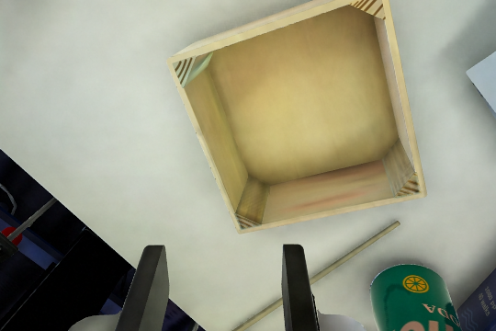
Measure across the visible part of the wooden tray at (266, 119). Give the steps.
Actual span ≈ 13.1 cm
Opposite edges: (195, 133), (406, 91)
Span in the image = √((406 − 195)² + (133 − 91)²) = 215 px
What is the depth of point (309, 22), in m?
0.279
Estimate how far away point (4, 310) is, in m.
1.644
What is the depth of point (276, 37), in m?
0.286
